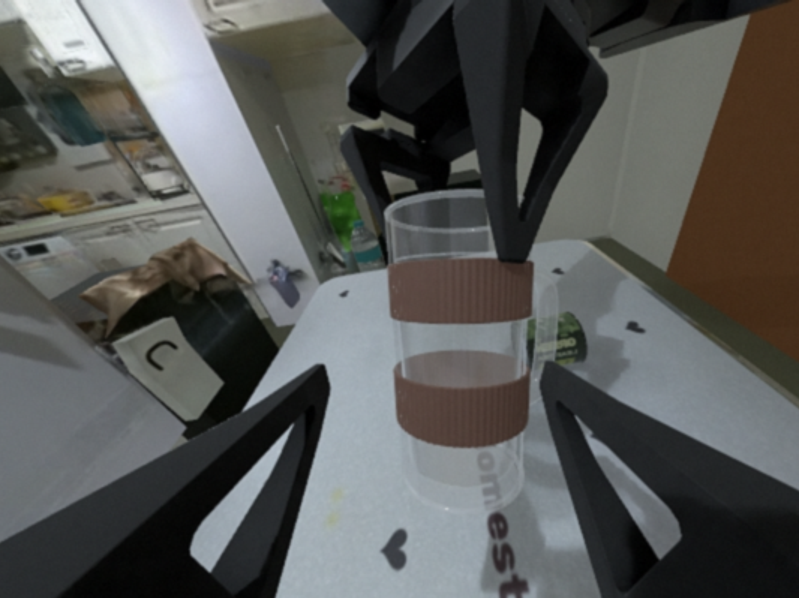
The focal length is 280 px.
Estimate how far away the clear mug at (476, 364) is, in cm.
11.0
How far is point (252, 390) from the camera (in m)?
1.18
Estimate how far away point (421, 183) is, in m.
0.18
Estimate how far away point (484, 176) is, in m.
0.10
